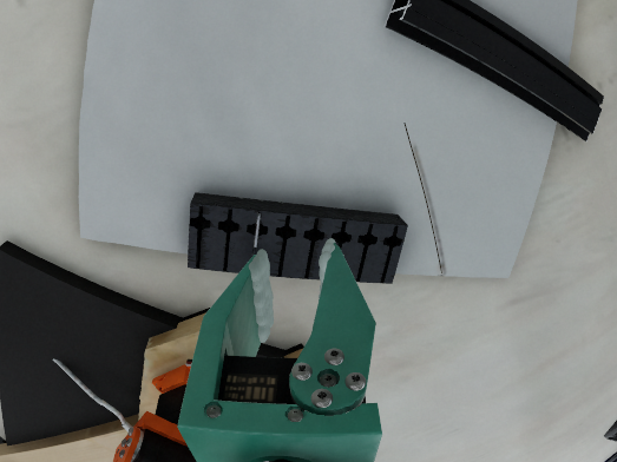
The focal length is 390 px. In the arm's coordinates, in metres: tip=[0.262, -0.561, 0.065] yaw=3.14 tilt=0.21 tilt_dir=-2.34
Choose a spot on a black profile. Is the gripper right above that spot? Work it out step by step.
Black profile: pixel (413, 11)
Spot straight below the gripper: (300, 235)
Offset right in the image ≈ 0.054 m
Offset up in the image ≈ 0.113 m
Image right, in the arm's axes = (cos(yaw), sin(yaw)) = (cos(3.14), sin(3.14)) = (-1.000, 0.002)
Image up, in the arm's axes = (-sin(yaw), cos(yaw)) = (-0.002, -1.000)
Move = offset right × image right + offset up × image up = 0.054 × (-1.000, 0.002) + 0.113 × (-0.002, -1.000) = (-0.054, -0.113) m
Target = tip + move = (0.262, -0.561) + (-0.054, -0.113) = (0.208, -0.674) m
Distance to move = √((-0.054)² + (-0.113)²) = 0.125 m
Lined up (within 0.02 m)? 0.125 ≥ 0.02, so no
